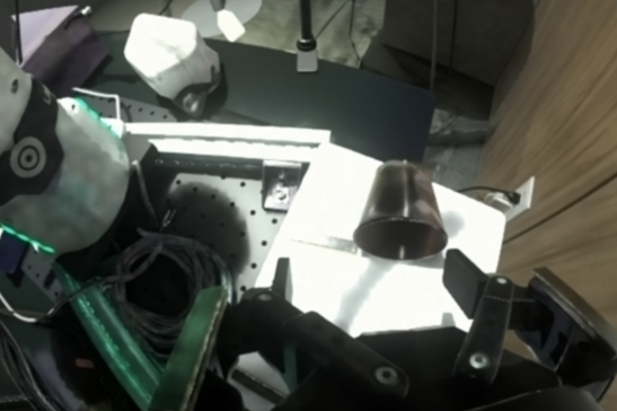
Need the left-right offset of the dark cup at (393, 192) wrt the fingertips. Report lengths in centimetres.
right 2.7 cm

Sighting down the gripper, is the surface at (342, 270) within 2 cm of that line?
no

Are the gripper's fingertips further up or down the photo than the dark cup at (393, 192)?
down

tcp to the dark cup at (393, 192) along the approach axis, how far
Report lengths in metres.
0.058 m

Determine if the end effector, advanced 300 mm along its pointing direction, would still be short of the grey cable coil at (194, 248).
no

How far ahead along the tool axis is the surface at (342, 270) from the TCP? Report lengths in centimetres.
7.9 cm

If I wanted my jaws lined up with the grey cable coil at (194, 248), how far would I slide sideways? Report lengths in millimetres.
left 146 mm

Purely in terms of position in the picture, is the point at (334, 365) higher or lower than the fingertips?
lower

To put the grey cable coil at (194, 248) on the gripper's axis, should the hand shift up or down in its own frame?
down

